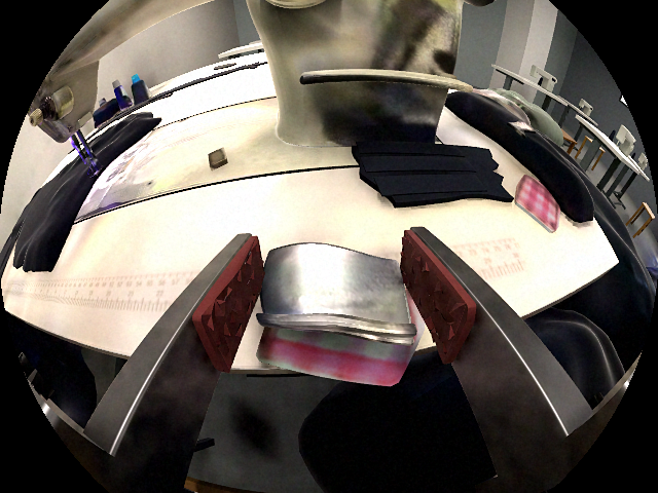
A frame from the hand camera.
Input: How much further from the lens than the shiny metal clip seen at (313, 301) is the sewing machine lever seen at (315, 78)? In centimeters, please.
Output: about 2.9 centimeters
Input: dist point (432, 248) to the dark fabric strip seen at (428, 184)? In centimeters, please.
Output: about 8.8 centimeters
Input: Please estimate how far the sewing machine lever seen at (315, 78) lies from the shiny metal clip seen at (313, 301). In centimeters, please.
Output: about 10.8 centimeters
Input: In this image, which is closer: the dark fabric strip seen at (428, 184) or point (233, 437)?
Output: the dark fabric strip seen at (428, 184)
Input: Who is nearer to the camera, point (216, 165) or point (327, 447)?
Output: point (327, 447)
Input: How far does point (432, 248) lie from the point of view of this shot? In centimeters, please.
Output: about 5.4 centimeters
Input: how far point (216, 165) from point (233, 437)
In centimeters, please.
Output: about 89.7 centimeters
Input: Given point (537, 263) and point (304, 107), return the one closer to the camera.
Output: point (537, 263)
